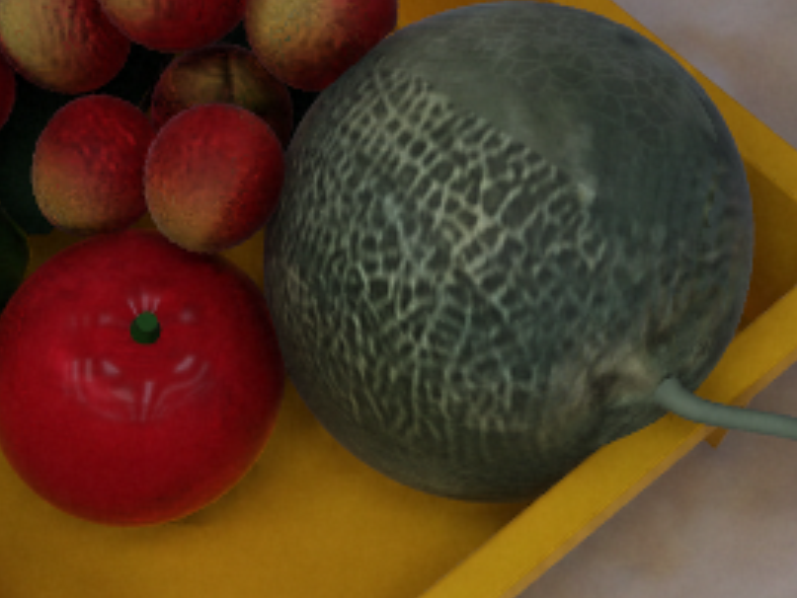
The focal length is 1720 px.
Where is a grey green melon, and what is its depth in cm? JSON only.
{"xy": [478, 253], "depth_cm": 38.5}
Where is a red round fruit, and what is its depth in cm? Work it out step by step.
Position in the image: (155, 330)
Opposite edges: (134, 227), (134, 526)
Span in pixels = 526 - 227 = 299 px
Physical span ≈ 7.7 cm
Distance = focal length · physical span / span in pixels = 1720 · 7.7 / 299 = 44.3 cm
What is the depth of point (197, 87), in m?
0.450
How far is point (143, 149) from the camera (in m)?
0.449
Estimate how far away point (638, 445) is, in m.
0.413
